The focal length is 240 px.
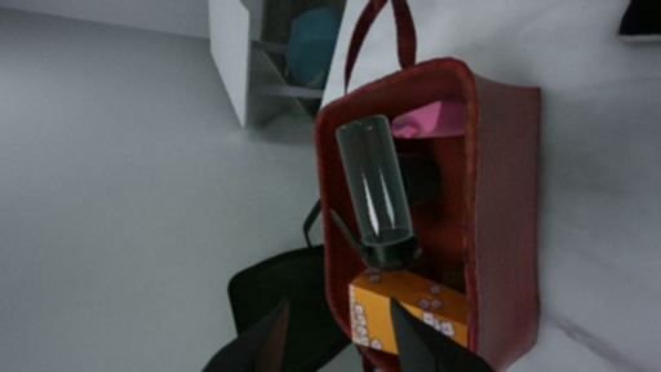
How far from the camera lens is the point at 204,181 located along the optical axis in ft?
4.60

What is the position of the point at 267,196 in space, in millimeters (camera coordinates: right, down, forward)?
(-376, 66, 1456)

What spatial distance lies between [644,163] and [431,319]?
26.0 centimetres

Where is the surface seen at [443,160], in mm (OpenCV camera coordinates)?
(181, -40, 389)

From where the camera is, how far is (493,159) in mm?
216

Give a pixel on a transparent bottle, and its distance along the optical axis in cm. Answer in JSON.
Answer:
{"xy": [369, 160], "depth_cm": 31.2}

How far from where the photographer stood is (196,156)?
151.7cm

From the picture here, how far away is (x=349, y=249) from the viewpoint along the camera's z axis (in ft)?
1.45

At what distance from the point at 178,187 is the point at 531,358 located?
1.50 meters

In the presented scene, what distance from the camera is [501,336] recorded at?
0.26m

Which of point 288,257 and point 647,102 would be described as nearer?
point 647,102

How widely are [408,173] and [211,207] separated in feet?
3.98

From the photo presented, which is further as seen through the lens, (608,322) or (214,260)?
(214,260)

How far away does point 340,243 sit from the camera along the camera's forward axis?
1.421ft

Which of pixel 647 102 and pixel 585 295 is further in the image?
pixel 585 295

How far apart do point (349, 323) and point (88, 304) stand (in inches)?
40.53

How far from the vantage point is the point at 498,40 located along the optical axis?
305mm

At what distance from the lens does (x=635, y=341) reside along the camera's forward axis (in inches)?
9.48
